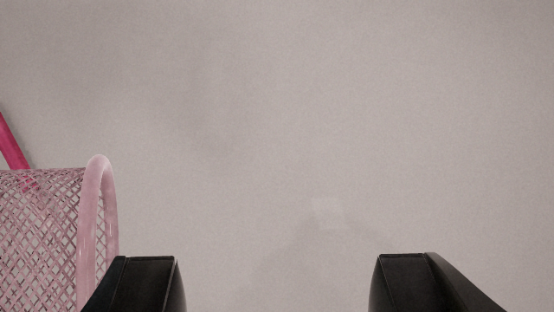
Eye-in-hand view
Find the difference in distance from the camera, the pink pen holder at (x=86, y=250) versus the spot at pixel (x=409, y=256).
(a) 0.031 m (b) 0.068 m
b
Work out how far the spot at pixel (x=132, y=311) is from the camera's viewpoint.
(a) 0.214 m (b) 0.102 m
b
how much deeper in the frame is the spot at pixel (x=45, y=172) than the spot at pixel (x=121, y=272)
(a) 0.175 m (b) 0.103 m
b
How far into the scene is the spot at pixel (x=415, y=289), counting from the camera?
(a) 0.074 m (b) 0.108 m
b
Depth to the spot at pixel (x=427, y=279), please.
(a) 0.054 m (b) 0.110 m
b
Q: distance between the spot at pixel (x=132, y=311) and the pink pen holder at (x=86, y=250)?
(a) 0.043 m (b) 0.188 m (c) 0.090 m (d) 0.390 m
c
